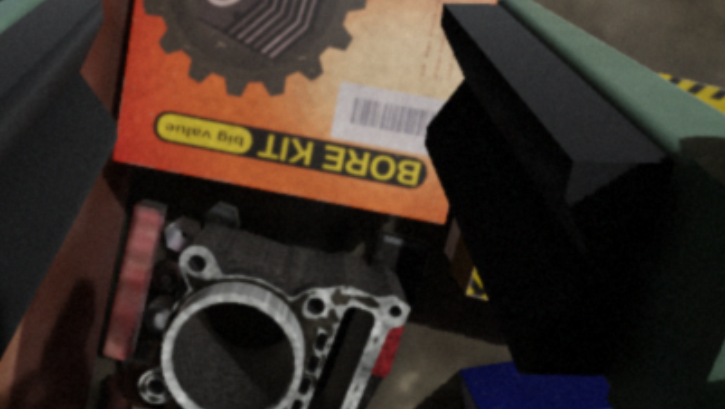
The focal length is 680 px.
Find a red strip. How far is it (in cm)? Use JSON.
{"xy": [134, 301], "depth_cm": 41.4}
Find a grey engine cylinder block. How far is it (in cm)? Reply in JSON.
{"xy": [255, 388], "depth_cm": 37.3}
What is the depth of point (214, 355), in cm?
40.4
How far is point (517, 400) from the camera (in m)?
0.370
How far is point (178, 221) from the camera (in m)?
0.410
